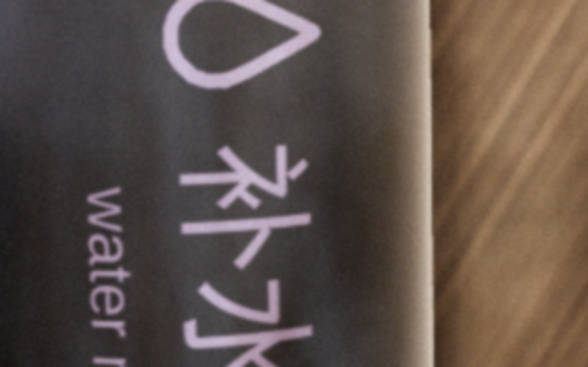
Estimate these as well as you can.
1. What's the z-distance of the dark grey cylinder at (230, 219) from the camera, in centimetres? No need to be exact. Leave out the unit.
8
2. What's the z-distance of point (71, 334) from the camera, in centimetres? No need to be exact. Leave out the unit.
8
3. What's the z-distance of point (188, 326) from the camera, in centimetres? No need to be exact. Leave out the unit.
8
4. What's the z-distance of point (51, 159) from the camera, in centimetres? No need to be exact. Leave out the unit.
8
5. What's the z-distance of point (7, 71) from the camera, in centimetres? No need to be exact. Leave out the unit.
8
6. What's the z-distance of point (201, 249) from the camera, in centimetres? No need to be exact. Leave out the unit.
8
